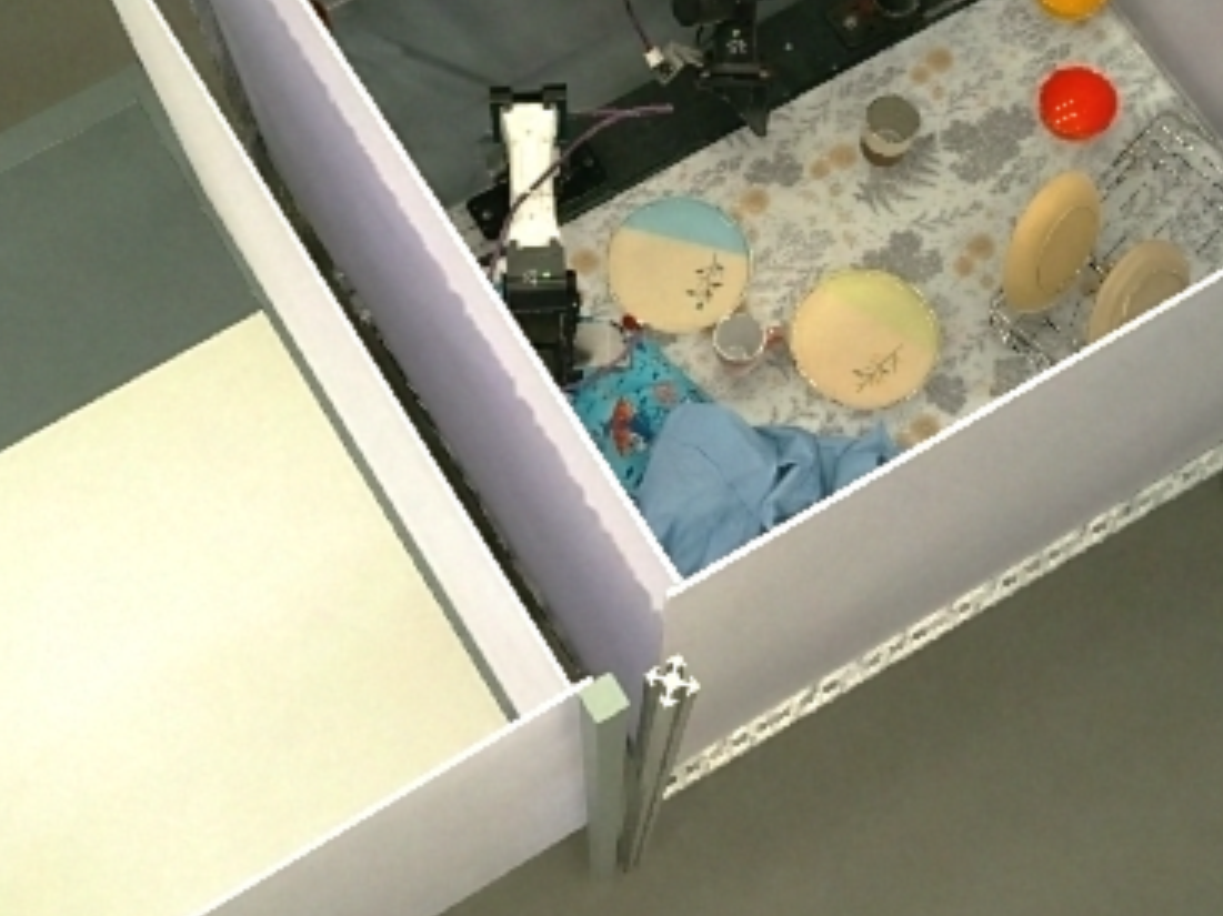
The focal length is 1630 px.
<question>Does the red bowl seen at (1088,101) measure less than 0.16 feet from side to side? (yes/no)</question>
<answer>No</answer>
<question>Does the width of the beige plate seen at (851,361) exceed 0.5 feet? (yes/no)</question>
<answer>Yes</answer>
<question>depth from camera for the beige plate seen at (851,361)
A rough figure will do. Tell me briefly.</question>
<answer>About 7 feet.</answer>
